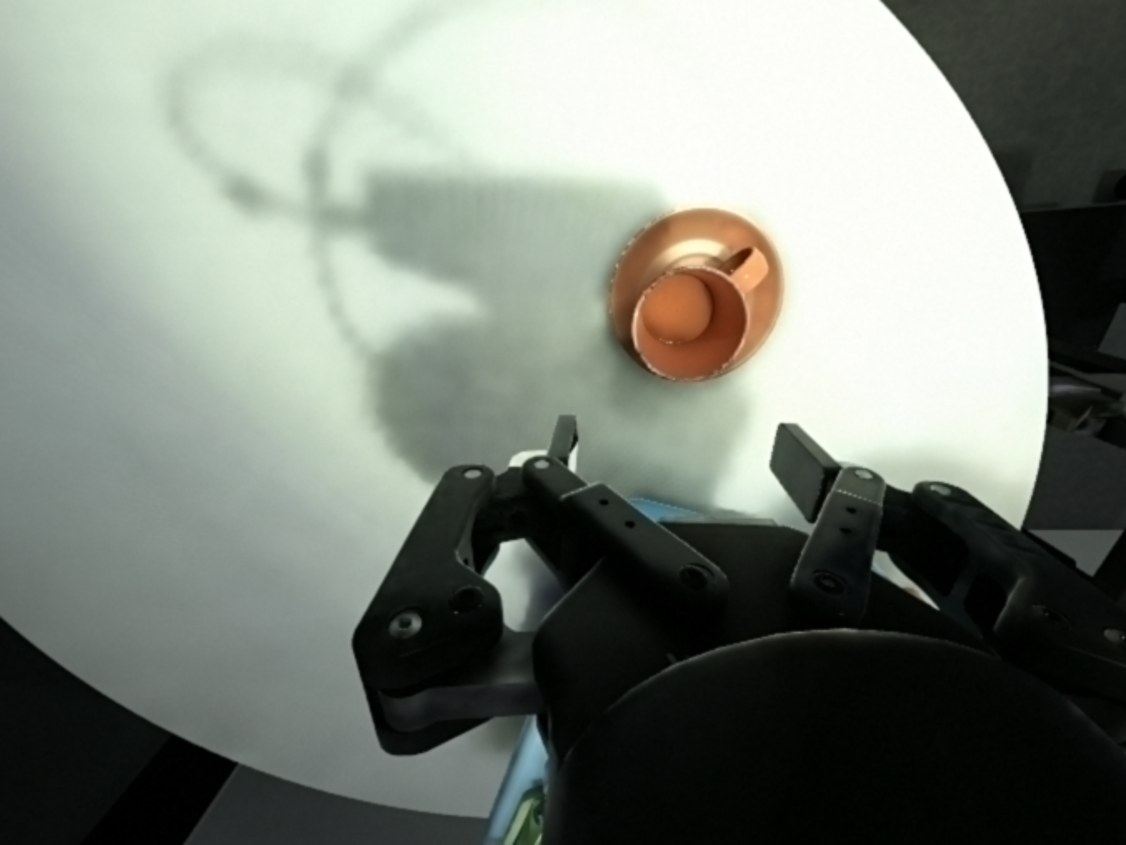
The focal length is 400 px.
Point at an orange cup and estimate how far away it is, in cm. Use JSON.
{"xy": [712, 330], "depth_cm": 23.7}
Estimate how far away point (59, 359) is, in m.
0.264
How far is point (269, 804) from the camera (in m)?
0.771
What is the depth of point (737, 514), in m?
0.319
